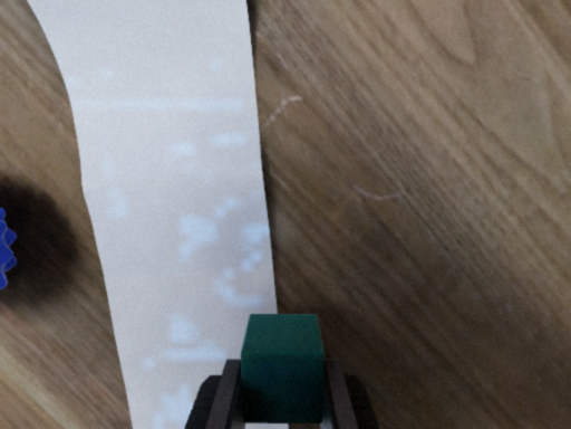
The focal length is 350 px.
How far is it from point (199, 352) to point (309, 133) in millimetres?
116

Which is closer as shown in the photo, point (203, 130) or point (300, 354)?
point (300, 354)

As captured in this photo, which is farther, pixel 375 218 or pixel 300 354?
pixel 375 218

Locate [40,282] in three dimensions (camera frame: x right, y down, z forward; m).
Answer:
(-0.116, 0.032, 0.163)

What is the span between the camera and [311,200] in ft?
0.509

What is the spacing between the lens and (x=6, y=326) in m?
0.167

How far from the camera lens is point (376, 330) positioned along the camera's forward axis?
166mm

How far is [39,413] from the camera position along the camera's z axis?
0.176 metres

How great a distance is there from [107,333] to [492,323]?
18.5 cm

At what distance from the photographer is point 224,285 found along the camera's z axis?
0.526ft

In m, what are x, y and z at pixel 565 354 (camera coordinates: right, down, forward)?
(0.136, 0.068, 0.168)

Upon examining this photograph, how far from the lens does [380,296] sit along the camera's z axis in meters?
0.163

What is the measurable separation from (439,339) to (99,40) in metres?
0.198

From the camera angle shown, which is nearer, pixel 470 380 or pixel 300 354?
pixel 300 354

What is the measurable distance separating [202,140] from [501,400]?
19.1 centimetres

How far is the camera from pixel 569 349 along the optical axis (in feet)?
0.549

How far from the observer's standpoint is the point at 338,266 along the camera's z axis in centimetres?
16.1
